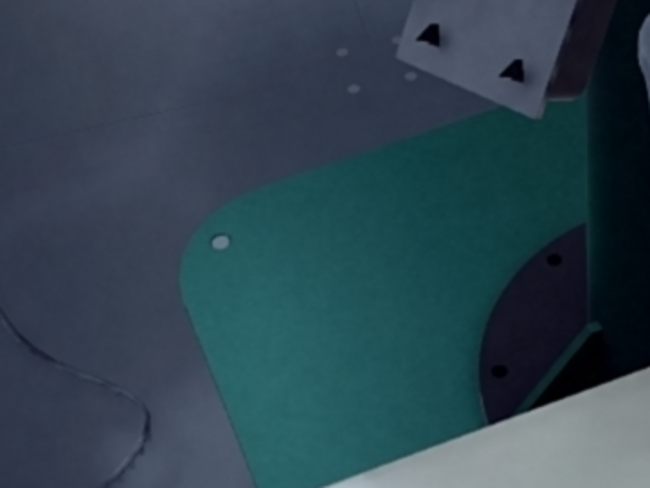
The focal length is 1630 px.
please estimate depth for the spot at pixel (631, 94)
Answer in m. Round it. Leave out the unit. 0.68
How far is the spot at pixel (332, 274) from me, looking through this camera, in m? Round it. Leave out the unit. 0.97
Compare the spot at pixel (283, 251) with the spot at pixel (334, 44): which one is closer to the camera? spot at pixel (283, 251)
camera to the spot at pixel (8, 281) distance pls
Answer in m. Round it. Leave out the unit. 1.34
